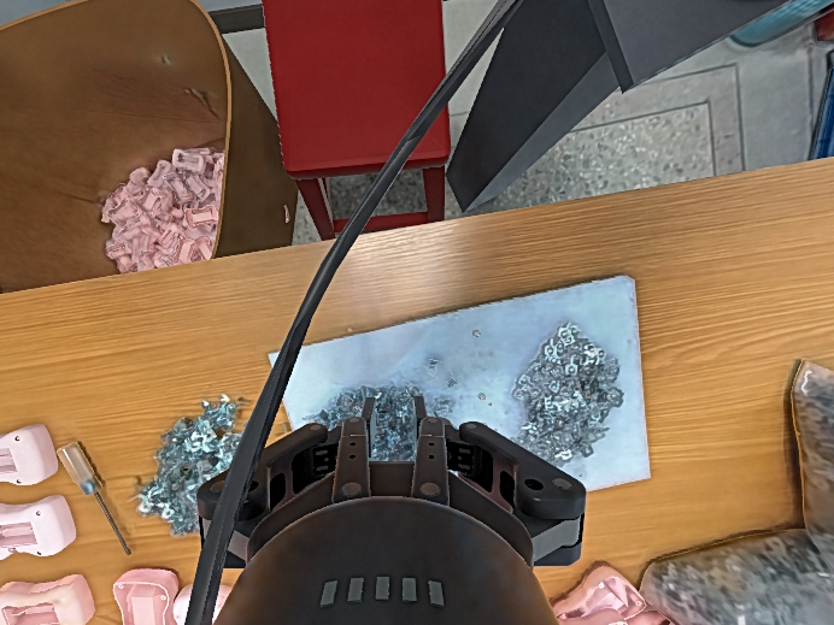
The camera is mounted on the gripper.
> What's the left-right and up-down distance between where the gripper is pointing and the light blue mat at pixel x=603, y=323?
right by 6.9 inches / up by 2.0 inches
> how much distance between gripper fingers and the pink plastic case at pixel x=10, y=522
14.9 inches
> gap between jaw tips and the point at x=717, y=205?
12.2 inches
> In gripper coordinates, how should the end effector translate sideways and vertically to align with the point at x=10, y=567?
left by 15.2 inches / down by 7.8 inches
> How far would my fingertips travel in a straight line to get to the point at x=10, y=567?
17.3 inches
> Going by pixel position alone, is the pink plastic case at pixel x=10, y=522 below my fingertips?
yes
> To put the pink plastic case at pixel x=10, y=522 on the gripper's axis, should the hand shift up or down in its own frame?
down
